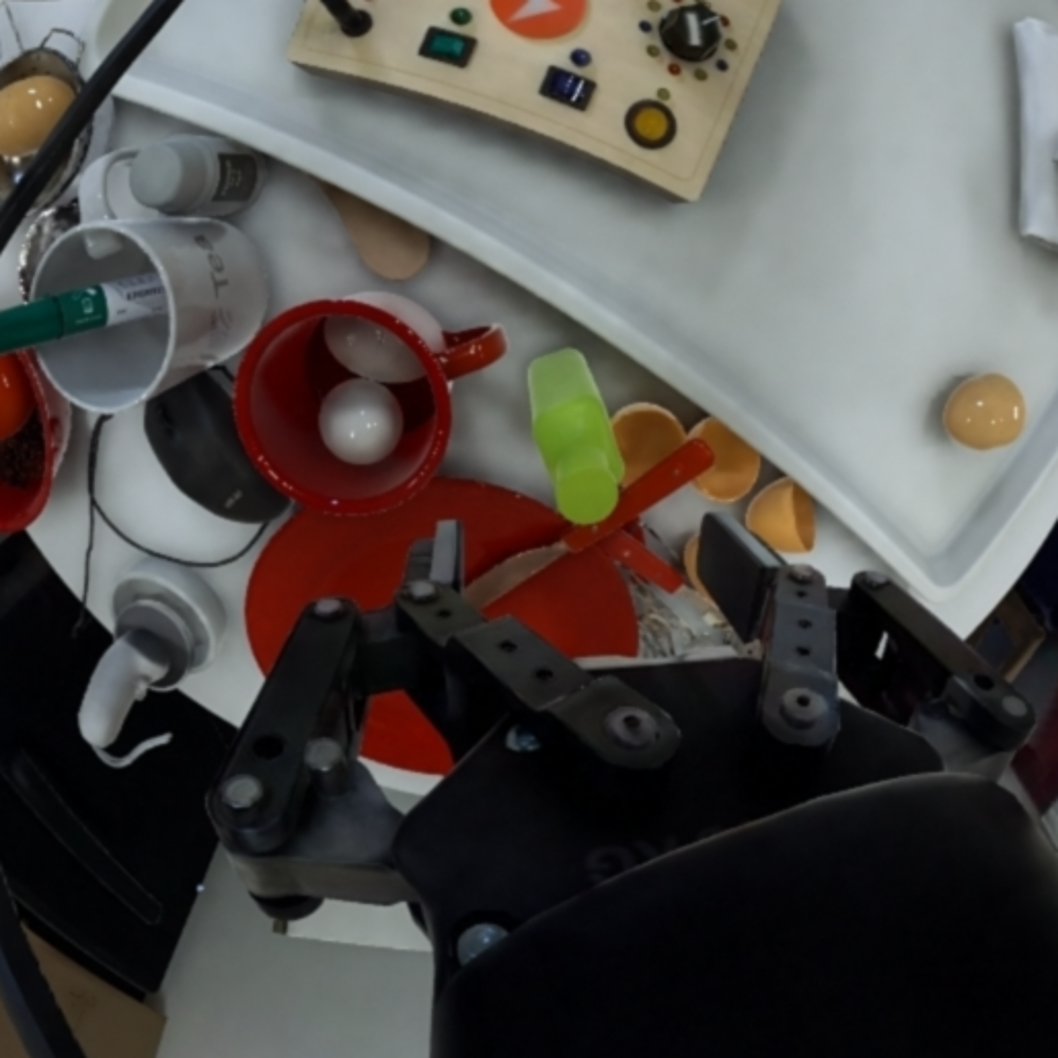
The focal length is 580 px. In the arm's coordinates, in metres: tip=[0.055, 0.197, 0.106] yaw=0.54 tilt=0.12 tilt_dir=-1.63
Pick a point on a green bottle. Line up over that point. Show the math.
Green bottle: at (598, 463)
Going straight down, the gripper lands at: (572, 497)
Error right in the image ≈ 0.010 m
Error up in the image ≈ 0.008 m
Image right, in the arm's axes = (cos(yaw), sin(yaw)) = (cos(0.54), sin(0.54)) = (0.858, 0.514)
Image up, in the arm's axes = (-sin(yaw), cos(yaw)) = (-0.514, 0.858)
Move = error right × image right + error up × image up = 0.010 × (0.858, 0.514) + 0.008 × (-0.514, 0.858) = (0.004, 0.012) m
Goal = tip + move = (0.055, 0.197) + (0.004, 0.012) = (0.059, 0.209) m
Length of the move = √(0.004² + 0.012²) = 0.013 m
Lined up to begin with (within 0.02 m)? 0.013 < 0.02, so yes
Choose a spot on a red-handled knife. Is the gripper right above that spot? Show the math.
Red-handled knife: at (676, 461)
Going straight down, the gripper lands at: (572, 497)
Error right in the image ≈ 0.060 m
Error up in the image ≈ -0.019 m (measured parallel to the ground, though from here the point appears above the landing spot)
Image right, in the arm's axes = (cos(yaw), sin(yaw)) = (cos(0.54), sin(0.54)) = (0.858, 0.514)
Image up, in the arm's axes = (-sin(yaw), cos(yaw)) = (-0.514, 0.858)
Move = error right × image right + error up × image up = 0.060 × (0.858, 0.514) + (-0.019) × (-0.514, 0.858) = (0.061, 0.015) m
Goal = tip + move = (0.055, 0.197) + (0.061, 0.015) = (0.116, 0.212) m
Length of the move = √(0.061² + 0.015²) = 0.063 m
Lined up (within 0.02 m)? 0.063 ≥ 0.02, so no
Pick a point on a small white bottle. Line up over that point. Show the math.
Small white bottle: at (198, 161)
Going straight down, the gripper lands at: (572, 497)
Error right in the image ≈ -0.148 m
Error up in the image ≈ 0.128 m
Image right, in the arm's axes = (cos(yaw), sin(yaw)) = (cos(0.54), sin(0.54)) = (0.858, 0.514)
Image up, in the arm's axes = (-sin(yaw), cos(yaw)) = (-0.514, 0.858)
Move = error right × image right + error up × image up = -0.148 × (0.858, 0.514) + 0.128 × (-0.514, 0.858) = (-0.193, 0.034) m
Goal = tip + move = (0.055, 0.197) + (-0.193, 0.034) = (-0.138, 0.231) m
Length of the move = √((-0.193)² + 0.034²) = 0.196 m
Lined up to begin with (within 0.02 m)? 0.196 ≥ 0.02, so no
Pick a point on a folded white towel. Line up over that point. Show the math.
Folded white towel: at (1044, 222)
Going straight down, the gripper lands at: (572, 497)
Error right in the image ≈ 0.303 m
Error up in the image ≈ 0.139 m
Image right, in the arm's axes = (cos(yaw), sin(yaw)) = (cos(0.54), sin(0.54)) = (0.858, 0.514)
Image up, in the arm's axes = (-sin(yaw), cos(yaw)) = (-0.514, 0.858)
Move = error right × image right + error up × image up = 0.303 × (0.858, 0.514) + 0.139 × (-0.514, 0.858) = (0.189, 0.275) m
Goal = tip + move = (0.055, 0.197) + (0.189, 0.275) = (0.244, 0.472) m
Length of the move = √(0.189² + 0.275²) = 0.334 m
Lined up to begin with (within 0.02 m)? 0.334 ≥ 0.02, so no
